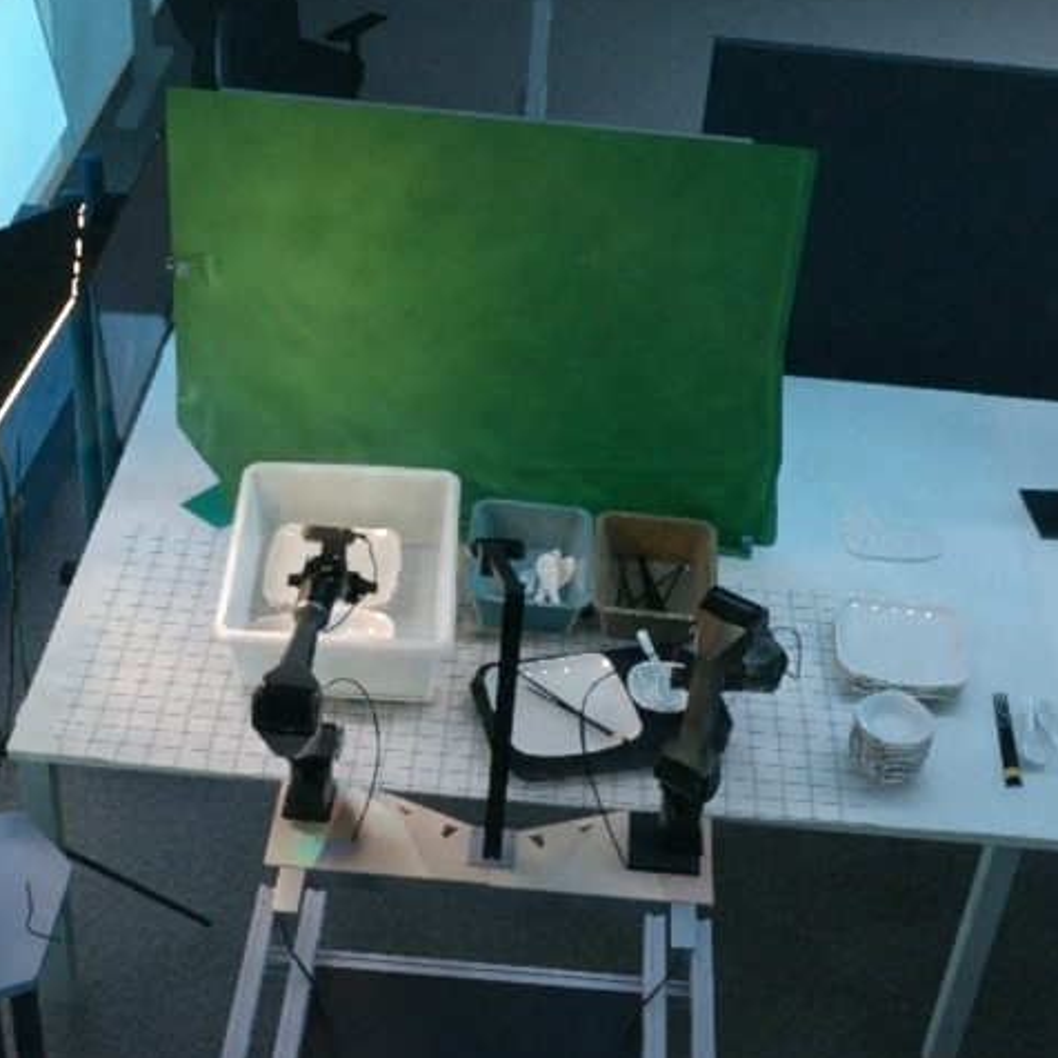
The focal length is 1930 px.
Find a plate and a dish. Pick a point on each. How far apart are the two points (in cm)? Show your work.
Plate: pixel (861, 621), depth ≈ 356.2 cm
Dish: pixel (887, 721), depth ≈ 327.6 cm
Gap in the image plane ≈ 15.5 cm
Depth gap = 356.2 - 327.6 = 28.6 cm
Total distance = sqrt(gap in the image plane^2 + depth gap^2) = sqrt(15.5^2 + 28.6^2) = 32.5 cm
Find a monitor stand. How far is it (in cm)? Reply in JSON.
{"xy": [1052, 518], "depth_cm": 393.8}
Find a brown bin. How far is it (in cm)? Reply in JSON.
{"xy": [619, 532], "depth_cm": 368.6}
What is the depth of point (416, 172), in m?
3.316
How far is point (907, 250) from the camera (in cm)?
415.3
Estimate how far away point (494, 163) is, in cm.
330.2
